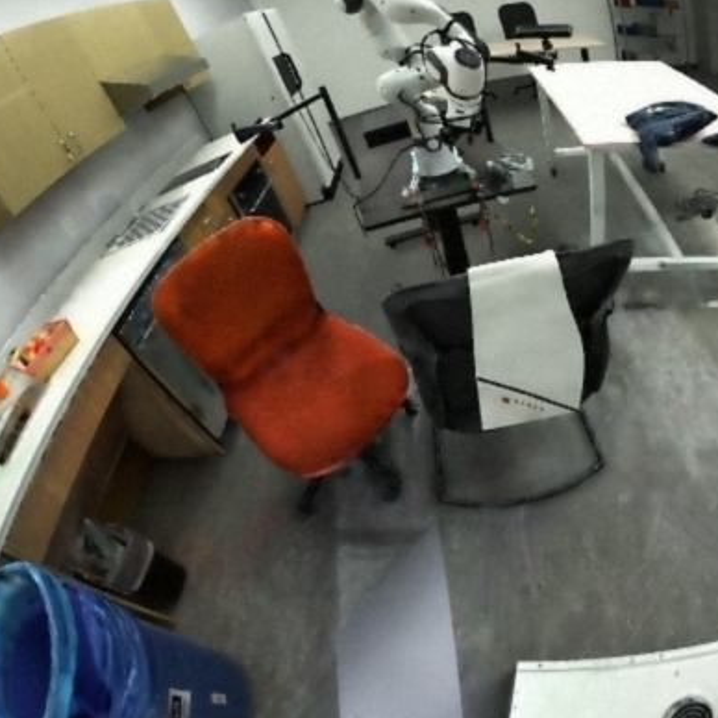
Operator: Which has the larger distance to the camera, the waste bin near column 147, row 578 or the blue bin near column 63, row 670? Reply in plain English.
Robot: That would be the waste bin.
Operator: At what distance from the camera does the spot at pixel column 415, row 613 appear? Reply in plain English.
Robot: The depth is 1.18 meters.
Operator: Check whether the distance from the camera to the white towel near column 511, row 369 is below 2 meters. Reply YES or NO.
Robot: YES
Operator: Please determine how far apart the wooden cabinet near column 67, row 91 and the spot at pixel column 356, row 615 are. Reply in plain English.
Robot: About 2.48 meters.
